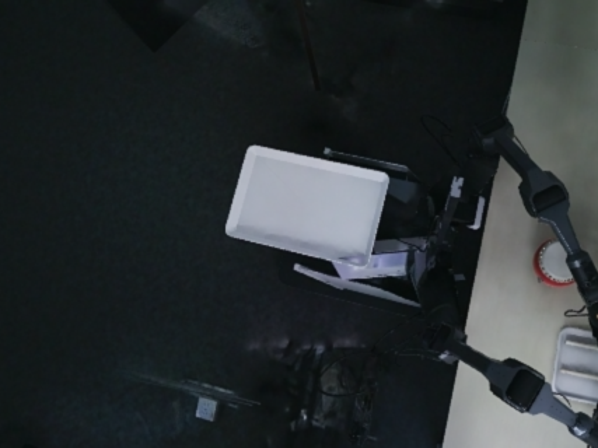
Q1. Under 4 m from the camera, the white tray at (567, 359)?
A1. yes

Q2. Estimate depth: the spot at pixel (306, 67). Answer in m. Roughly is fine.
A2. around 2.8 m

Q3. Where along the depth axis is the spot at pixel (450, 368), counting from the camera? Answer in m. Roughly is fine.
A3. around 2.5 m

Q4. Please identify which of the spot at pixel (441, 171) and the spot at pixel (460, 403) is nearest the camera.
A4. the spot at pixel (460, 403)

